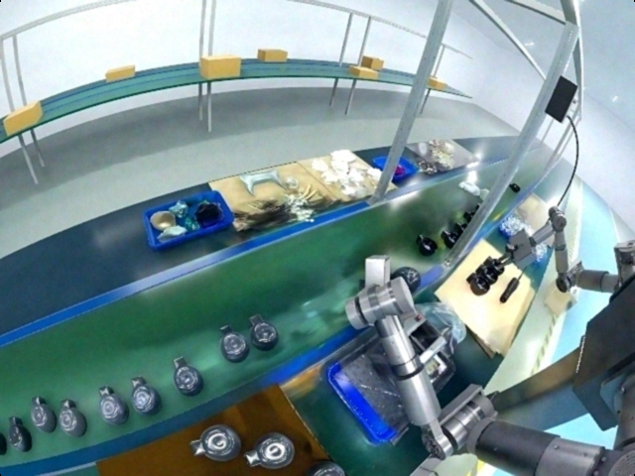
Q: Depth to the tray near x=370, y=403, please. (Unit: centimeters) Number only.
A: 61.2
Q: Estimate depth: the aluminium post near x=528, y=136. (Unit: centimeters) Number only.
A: 60.3
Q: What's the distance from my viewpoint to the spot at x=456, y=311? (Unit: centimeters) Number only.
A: 83.6
